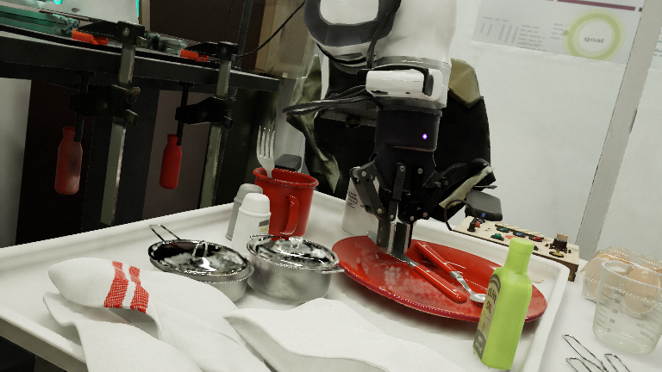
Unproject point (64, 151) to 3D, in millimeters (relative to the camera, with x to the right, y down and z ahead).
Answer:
(-349, -45, 765)

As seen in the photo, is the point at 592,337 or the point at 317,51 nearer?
the point at 592,337

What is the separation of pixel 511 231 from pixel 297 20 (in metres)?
1.211

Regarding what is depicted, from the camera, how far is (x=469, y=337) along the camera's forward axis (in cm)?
58.6

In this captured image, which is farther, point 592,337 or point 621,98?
point 621,98

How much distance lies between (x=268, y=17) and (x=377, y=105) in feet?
4.211

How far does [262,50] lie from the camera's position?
73.64 inches

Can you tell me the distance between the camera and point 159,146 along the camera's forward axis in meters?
1.709

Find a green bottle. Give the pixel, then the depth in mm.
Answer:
(497, 324), 520 mm

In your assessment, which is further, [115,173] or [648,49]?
[648,49]

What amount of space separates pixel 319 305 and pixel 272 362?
0.395ft

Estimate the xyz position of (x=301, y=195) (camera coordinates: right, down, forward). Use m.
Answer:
(-0.040, 0.013, 0.780)

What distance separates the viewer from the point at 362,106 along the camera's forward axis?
729mm

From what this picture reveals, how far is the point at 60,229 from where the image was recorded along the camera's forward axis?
1.775 meters

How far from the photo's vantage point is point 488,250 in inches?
34.66

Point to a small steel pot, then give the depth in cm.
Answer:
(309, 283), 58.1 cm

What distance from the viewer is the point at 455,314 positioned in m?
0.575

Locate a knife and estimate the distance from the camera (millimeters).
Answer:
[455,294], 587 millimeters

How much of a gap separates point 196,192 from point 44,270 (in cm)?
141.8

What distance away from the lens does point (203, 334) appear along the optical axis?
0.391 metres

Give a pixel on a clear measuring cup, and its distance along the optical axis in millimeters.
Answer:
(640, 290), 613 millimeters
